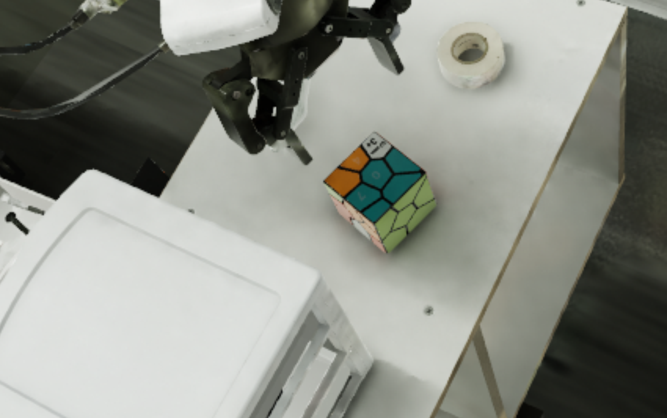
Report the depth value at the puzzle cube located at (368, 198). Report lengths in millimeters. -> 860 millimetres
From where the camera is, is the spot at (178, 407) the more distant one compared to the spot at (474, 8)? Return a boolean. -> False
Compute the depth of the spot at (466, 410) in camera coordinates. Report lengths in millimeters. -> 1096 millimetres
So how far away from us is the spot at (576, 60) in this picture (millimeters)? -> 939 millimetres
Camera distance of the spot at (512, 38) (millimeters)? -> 962 millimetres
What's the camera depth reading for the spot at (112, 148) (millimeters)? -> 1998 millimetres
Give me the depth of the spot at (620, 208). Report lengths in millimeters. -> 1741 millimetres
